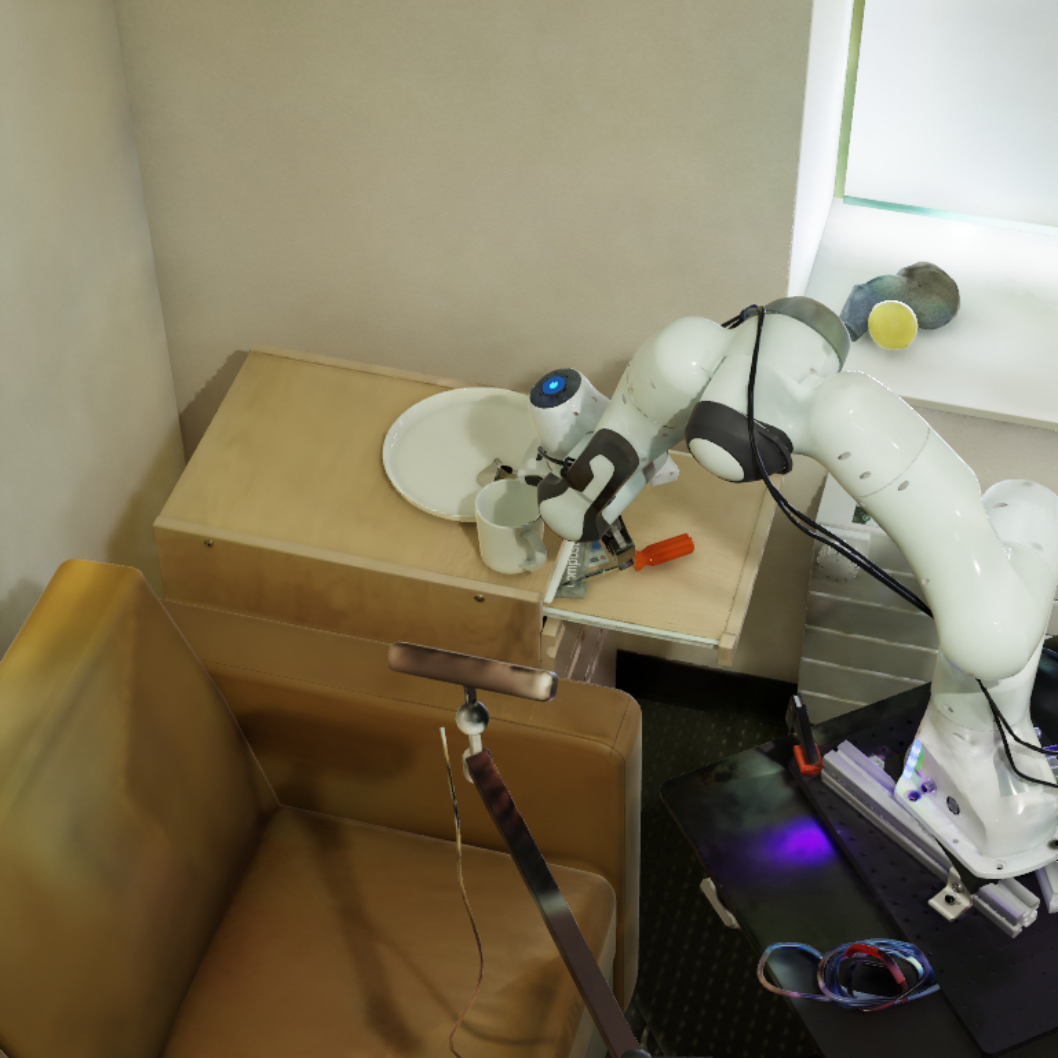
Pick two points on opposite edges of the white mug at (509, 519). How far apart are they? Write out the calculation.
True size ≈ 12.4 cm
Edge pixels: (504, 479), (516, 572)
Apparent size = √((516 − 504)² + (572 − 479)²) = 94 px
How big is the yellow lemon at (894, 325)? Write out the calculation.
True size ≈ 6.9 cm
Edge pixels: (867, 325), (917, 325)
Apparent size = 917 − 867 = 50 px
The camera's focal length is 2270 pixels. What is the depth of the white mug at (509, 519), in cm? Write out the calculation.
Depth = focal length × true size / apparent size = 2270 × 12.4 / 94 = 299.4 cm
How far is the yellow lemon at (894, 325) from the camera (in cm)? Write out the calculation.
Depth = focal length × true size / apparent size = 2270 × 6.9 / 50 = 313.3 cm
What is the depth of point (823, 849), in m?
2.68
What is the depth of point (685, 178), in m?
3.04
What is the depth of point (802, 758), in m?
2.74
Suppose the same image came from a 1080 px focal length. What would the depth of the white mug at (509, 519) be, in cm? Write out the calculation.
Depth = focal length × true size / apparent size = 1080 × 12.4 / 94 = 142.5 cm
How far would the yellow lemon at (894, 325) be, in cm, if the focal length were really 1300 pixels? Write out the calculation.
Depth = focal length × true size / apparent size = 1300 × 6.9 / 50 = 179.4 cm
